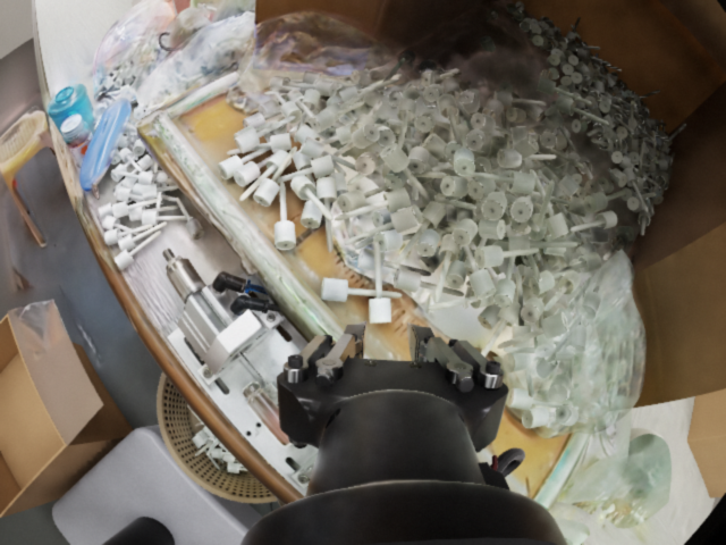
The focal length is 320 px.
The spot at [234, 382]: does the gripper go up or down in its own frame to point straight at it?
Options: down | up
down
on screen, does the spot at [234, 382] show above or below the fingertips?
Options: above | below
below
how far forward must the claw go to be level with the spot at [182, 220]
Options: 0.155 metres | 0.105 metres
0.155 metres
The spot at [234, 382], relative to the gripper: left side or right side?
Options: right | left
left
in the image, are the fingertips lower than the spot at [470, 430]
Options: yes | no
no
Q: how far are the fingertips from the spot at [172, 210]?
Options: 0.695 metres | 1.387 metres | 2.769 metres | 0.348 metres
0.348 metres
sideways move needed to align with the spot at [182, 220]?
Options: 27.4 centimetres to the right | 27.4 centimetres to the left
27.4 centimetres to the left
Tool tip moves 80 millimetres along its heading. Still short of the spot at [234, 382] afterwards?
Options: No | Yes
No
